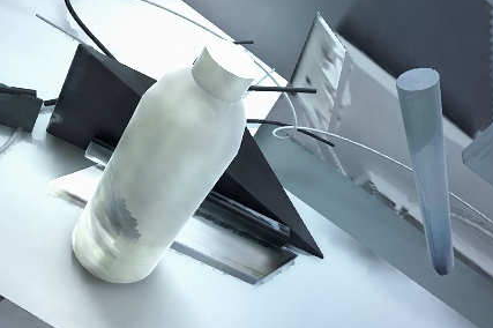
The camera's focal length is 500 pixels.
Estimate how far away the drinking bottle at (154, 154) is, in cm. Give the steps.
Actual span ≈ 6.9 cm
Edge pixels: (121, 137), (214, 185)
Span in the image = √((214 - 121)² + (185 - 137)²) = 105 px
Depth = focal length × actual span / span in the image = 500 × 6.9 / 105 = 32.9 cm
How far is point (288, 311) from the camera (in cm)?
49.2
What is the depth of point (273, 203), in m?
0.529
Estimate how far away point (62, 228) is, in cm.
41.0
